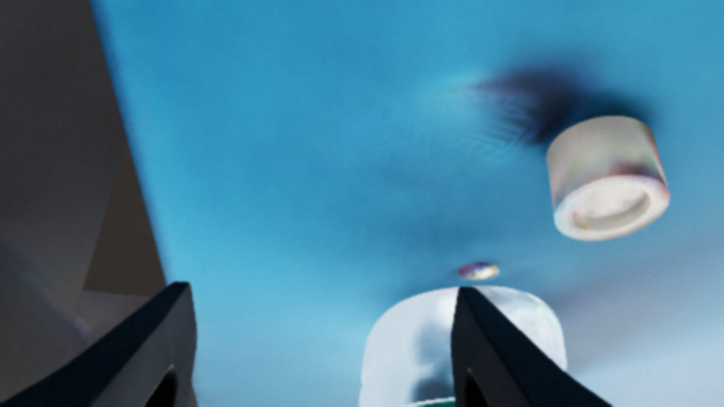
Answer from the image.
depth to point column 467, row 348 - 105 millimetres
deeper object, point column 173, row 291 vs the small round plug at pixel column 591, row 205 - The small round plug at pixel column 591, row 205
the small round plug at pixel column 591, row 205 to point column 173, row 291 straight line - 83 millimetres
